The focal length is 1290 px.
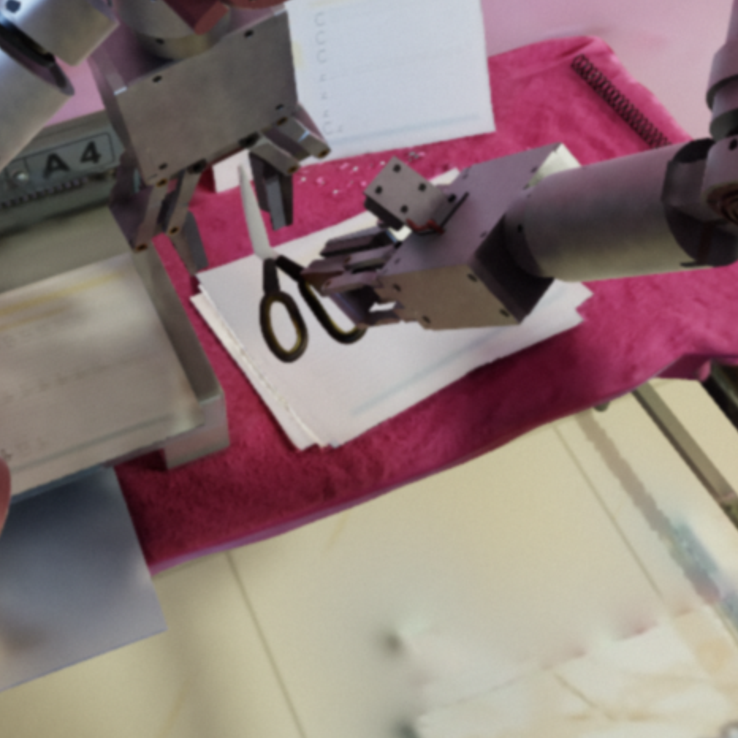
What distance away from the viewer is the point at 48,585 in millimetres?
788

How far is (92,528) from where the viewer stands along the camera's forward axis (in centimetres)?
80.9

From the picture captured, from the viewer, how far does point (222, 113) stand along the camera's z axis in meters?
0.571

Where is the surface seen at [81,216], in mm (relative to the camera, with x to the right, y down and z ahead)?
(-200, -106, 888)

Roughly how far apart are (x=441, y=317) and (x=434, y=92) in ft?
1.353

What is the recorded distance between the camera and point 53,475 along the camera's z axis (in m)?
0.765

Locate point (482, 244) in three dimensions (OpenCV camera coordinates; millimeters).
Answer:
(50, -56, 580)

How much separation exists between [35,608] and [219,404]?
16.3 centimetres

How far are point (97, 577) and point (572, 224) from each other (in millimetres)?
401

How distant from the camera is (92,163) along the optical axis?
0.849 metres

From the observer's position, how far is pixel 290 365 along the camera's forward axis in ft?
2.905

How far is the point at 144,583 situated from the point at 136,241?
24.6 centimetres

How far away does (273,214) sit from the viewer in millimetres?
706

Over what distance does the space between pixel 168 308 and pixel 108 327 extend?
0.042m

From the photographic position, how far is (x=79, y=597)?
2.573 feet

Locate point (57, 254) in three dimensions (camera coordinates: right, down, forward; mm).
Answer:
(-212, -78, 867)

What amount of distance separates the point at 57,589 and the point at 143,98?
1.204ft

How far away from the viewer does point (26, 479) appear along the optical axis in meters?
0.763
